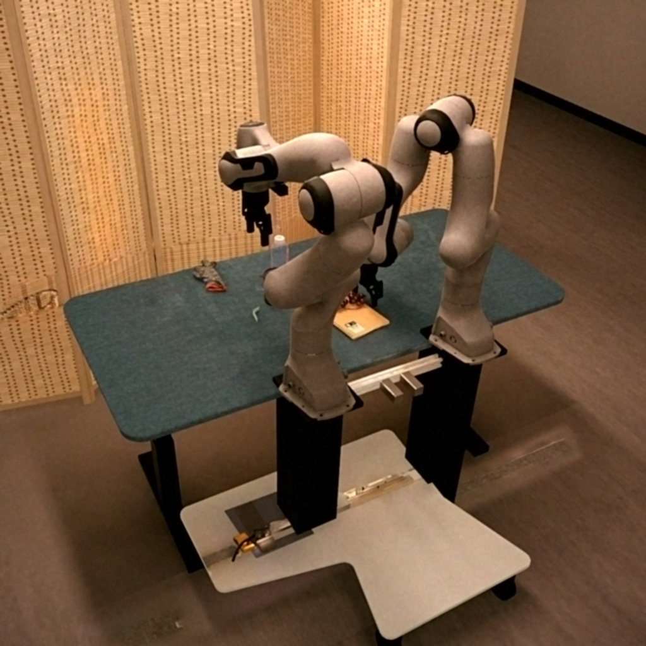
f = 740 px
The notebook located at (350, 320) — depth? roughly 2.28 m
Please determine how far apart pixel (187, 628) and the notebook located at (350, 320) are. roughly 1.06 m
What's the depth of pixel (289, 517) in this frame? roughly 2.30 m
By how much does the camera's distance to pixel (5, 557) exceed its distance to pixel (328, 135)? roughly 0.85 m
